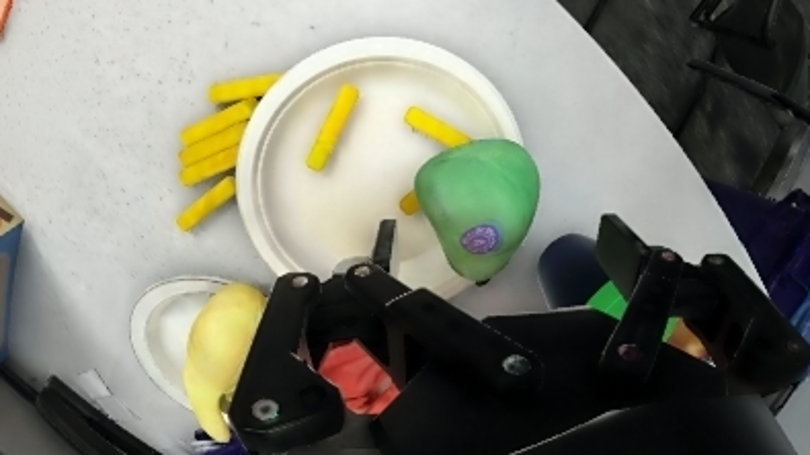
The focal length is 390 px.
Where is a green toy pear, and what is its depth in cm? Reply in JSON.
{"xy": [495, 193], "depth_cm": 18.5}
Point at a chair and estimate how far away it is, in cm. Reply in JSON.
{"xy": [753, 19], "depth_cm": 72.8}
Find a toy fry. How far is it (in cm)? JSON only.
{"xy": [452, 136], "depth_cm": 23.1}
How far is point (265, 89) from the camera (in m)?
0.208
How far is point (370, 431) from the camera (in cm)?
6.8
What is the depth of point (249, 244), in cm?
24.2
